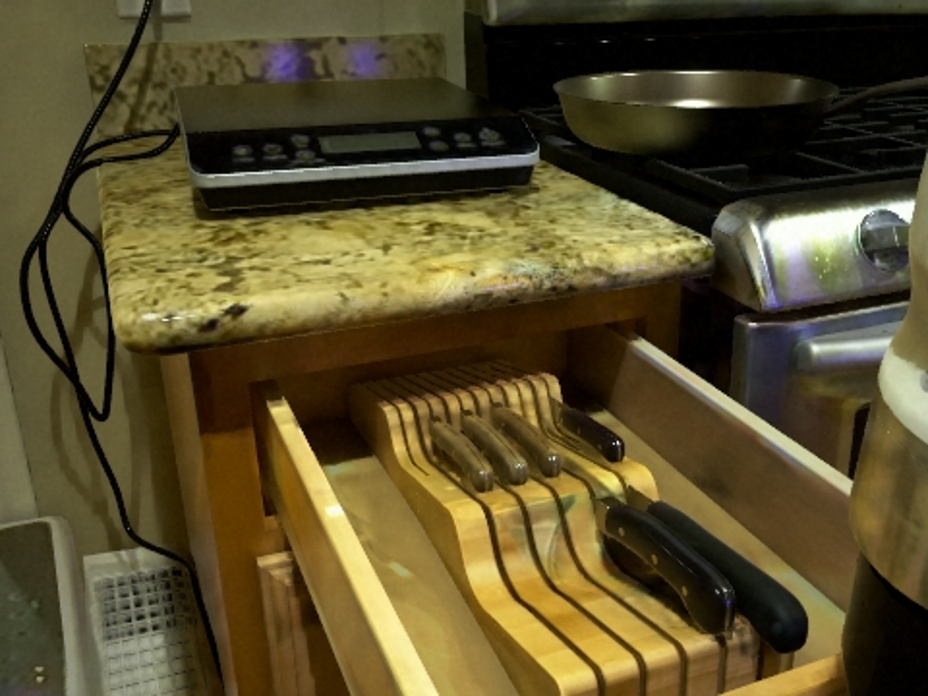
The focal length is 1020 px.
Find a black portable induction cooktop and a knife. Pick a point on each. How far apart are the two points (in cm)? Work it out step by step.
Black portable induction cooktop: pixel (335, 124), depth ~ 87.5 cm
Knife: pixel (507, 420), depth ~ 70.6 cm
Offset in the image plane ~ 28.9 cm
Depth offset = 87.5 - 70.6 = 16.9 cm
Straight-line distance = sqrt(offset in the image plane**2 + depth offset**2) = sqrt(28.9**2 + 16.9**2) = 33.5 cm
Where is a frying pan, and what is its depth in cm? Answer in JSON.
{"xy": [772, 111], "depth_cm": 88.0}
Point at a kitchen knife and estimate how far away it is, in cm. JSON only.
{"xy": [611, 517], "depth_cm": 59.2}
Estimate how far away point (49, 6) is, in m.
1.10
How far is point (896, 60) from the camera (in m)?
1.43
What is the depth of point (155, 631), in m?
1.09
